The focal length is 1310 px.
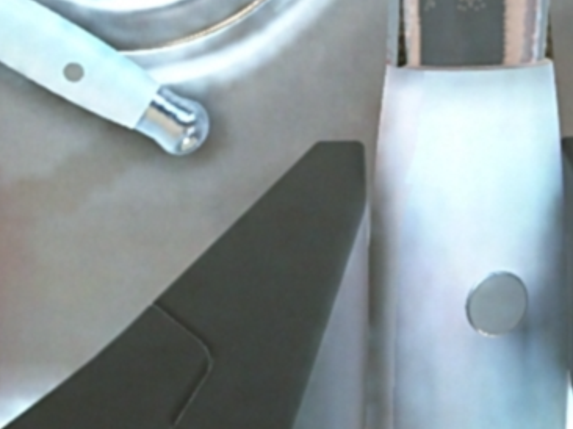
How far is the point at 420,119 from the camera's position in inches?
3.75

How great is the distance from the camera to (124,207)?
1.119 feet

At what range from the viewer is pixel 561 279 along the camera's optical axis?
0.10 meters

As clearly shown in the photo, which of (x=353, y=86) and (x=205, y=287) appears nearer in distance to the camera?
(x=205, y=287)

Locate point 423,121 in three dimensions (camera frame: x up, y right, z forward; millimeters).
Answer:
(7, 10, 95)

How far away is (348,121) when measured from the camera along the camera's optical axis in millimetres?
333

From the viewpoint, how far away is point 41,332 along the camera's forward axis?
348mm

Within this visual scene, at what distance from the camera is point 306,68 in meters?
0.33

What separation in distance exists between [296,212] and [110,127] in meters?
0.25

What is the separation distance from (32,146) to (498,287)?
0.836 ft

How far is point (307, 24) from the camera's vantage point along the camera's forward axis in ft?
1.08

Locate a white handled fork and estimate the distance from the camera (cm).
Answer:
[24, 50], 31.7 cm

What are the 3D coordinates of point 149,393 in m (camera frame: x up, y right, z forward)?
(-0.009, -0.007, 0.068)

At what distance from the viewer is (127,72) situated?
1.052ft

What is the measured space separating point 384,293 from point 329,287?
0.02 m
